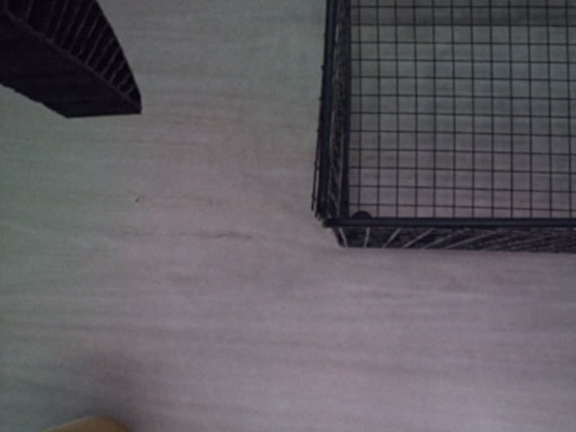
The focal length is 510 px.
What is the forward (approach-axis) distance from the jaw tips to the black wire basket at column 361, row 226 (centimetres)? Number only.
1.3
Is the gripper to the left of the black wire basket at column 361, row 226 in the image?
Yes
Give the straight-line distance between point column 396, row 43 and the tool tip. In centimetres, please. Number only.
25.2
where's point column 93, row 423 from the tool tip, lateral vertical and depth
In centimetres, please.
10.0 left, 9.9 down, 13.9 forward
In the gripper's own frame, where vertically is the black wire basket at column 361, row 226 compared with the gripper's line of pointing (centimetres)?
1.9 up
